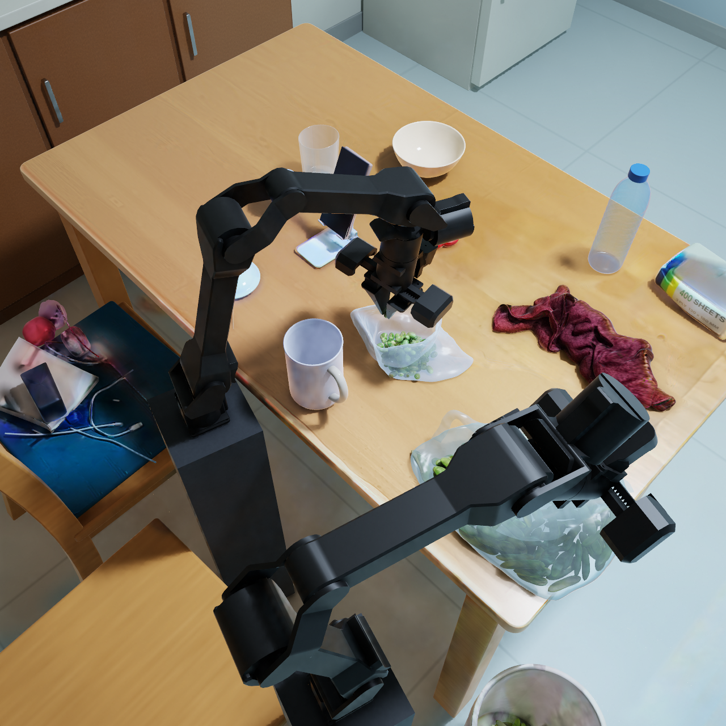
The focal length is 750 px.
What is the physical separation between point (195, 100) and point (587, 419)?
1324mm

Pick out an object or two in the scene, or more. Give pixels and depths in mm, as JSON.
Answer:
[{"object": "china mug", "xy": [321, 359], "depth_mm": 1203}, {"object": "dark box", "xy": [49, 398], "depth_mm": 1453}, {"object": "china rice bowl", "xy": [430, 156], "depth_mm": 1530}, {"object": "clear water bottle", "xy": [608, 247], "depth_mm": 1300}, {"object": "maroon towel", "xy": [554, 333], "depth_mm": 1246}]

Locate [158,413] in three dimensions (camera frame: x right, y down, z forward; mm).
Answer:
(-322, 79, 1175)

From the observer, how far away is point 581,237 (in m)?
1.409

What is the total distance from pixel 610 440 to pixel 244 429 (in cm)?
65.3

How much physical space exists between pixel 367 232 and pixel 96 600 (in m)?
0.820

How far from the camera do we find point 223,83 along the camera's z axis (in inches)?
66.60

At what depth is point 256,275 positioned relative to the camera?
1.331 meters

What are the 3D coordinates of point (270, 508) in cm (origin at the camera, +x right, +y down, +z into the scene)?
(-16.9, 26.7, 137.1)

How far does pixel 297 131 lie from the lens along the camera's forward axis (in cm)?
159.1

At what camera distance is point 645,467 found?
112.3 cm

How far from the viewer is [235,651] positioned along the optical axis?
0.607 m

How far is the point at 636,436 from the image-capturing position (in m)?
0.708

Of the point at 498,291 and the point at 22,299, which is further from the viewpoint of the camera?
the point at 22,299

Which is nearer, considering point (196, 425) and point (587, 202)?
point (196, 425)

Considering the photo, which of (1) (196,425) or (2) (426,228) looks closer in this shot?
(2) (426,228)

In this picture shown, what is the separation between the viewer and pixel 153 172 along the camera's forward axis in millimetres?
1509

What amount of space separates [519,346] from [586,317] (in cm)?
11.7
